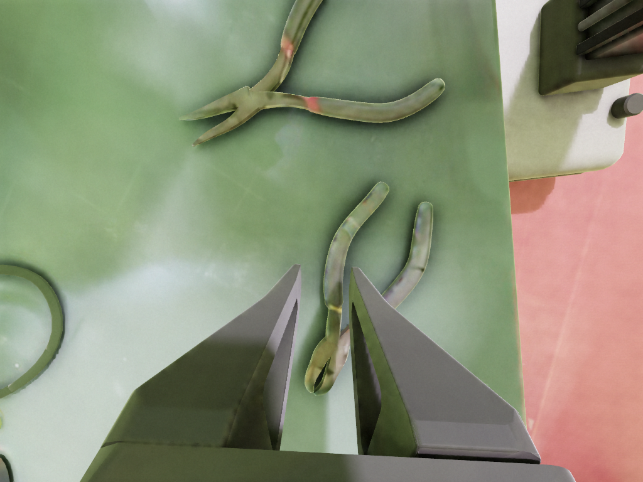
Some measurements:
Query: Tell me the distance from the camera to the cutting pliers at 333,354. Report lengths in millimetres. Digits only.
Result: 140
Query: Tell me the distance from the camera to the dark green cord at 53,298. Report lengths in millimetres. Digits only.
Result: 142
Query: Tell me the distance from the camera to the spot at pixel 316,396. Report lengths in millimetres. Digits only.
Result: 152
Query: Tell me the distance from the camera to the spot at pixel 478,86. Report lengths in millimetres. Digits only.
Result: 119
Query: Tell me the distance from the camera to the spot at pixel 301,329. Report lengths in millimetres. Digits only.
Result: 145
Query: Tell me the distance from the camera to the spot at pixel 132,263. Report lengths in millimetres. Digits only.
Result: 140
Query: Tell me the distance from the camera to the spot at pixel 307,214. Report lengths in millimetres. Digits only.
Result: 133
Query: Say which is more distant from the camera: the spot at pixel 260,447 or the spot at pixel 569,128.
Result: spot at pixel 569,128
